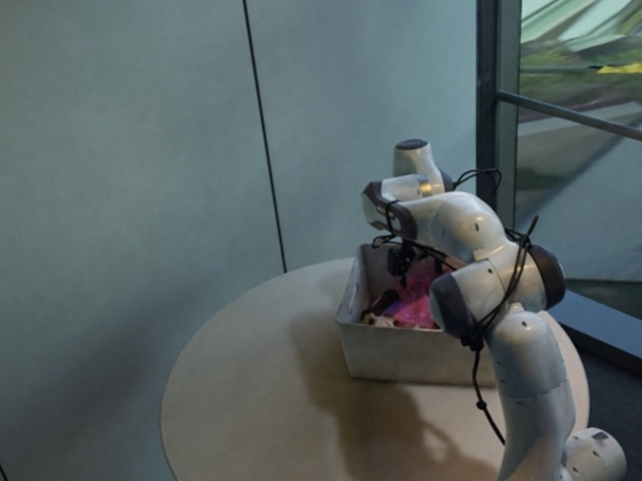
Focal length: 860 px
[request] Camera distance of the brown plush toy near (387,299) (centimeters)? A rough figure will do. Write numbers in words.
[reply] one hundred ninety-three centimetres
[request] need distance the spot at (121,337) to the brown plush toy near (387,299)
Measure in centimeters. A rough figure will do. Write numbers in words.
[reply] seventy-four centimetres
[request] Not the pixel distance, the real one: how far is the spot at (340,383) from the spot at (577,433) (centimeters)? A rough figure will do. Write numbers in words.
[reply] fifty-nine centimetres
